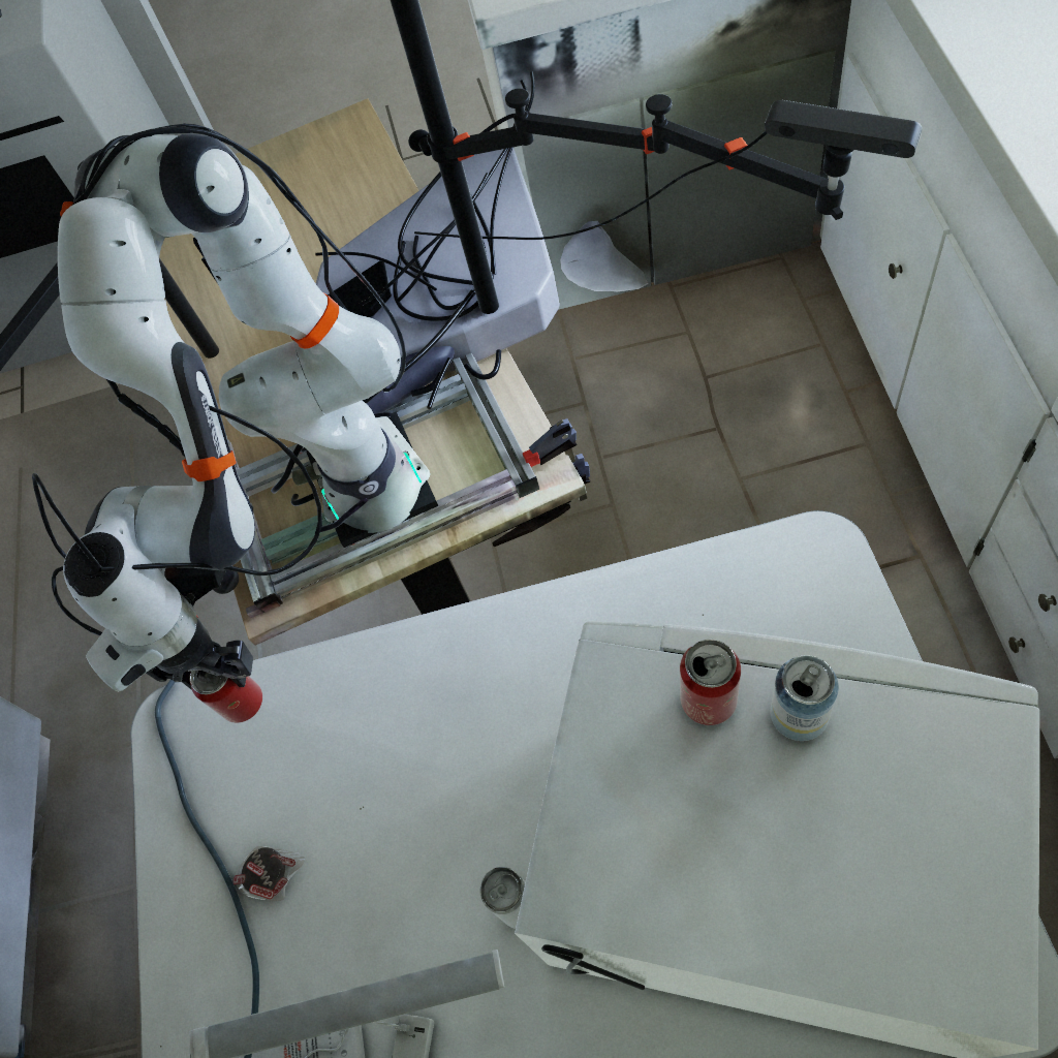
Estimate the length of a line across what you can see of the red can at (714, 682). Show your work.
Actual size ≈ 6.4 cm
Edge pixels: (679, 682), (739, 682)
Size in pixels = 739 - 679 = 60 px
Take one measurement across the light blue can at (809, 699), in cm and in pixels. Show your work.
Actual size ≈ 6.3 cm
Edge pixels: (774, 688), (832, 707)
Size in pixels = √((832 - 774)² + (707 - 688)²) = 61 px
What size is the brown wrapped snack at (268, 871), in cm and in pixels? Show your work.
Actual size ≈ 7.1 cm
Edge pixels: (244, 859), (287, 882)
Size in pixels = √((287 - 244)² + (882 - 859)²) = 49 px
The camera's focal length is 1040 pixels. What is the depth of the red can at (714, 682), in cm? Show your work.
Distance = focal length · actual size / size in pixels = 1040 · 6.4 / 60 = 110.9 cm
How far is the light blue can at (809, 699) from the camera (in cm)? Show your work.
Distance = focal length · actual size / size in pixels = 1040 · 6.3 / 61 = 107.4 cm
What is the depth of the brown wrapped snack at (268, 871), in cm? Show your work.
Distance = focal length · actual size / size in pixels = 1040 · 7.1 / 49 = 150.7 cm
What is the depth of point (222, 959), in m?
1.45
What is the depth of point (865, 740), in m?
1.16
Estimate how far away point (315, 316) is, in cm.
134.7
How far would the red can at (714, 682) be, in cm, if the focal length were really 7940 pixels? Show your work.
Distance = focal length · actual size / size in pixels = 7940 · 6.4 / 60 = 846.9 cm
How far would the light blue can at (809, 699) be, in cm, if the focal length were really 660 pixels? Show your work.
Distance = focal length · actual size / size in pixels = 660 · 6.3 / 61 = 68.2 cm
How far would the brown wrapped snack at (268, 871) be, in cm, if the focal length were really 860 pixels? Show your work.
Distance = focal length · actual size / size in pixels = 860 · 7.1 / 49 = 124.6 cm
